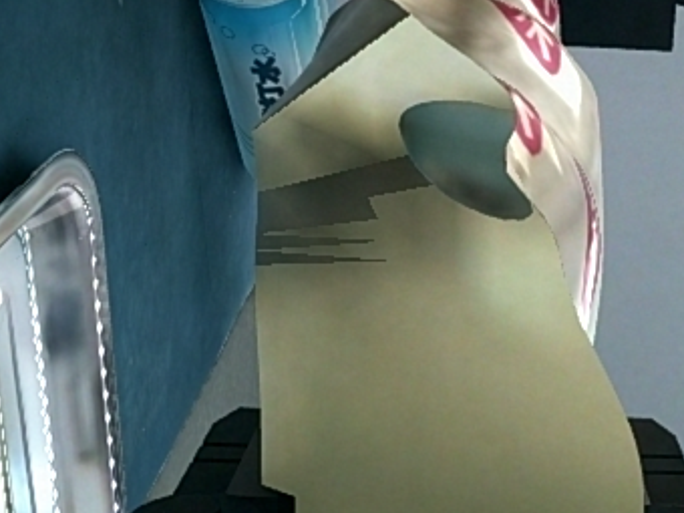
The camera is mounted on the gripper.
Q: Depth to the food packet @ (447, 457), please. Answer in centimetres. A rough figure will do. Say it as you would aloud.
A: Eleven centimetres
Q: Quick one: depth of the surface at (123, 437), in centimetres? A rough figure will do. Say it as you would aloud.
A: Fifty-three centimetres
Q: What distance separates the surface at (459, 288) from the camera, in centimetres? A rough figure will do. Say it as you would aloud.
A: Ten centimetres
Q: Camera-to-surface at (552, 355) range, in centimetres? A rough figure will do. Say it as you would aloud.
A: Ten centimetres
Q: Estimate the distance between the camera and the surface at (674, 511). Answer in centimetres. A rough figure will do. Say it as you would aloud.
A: Eleven centimetres
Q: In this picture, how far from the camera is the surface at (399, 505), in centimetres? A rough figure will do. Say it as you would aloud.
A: Eleven centimetres
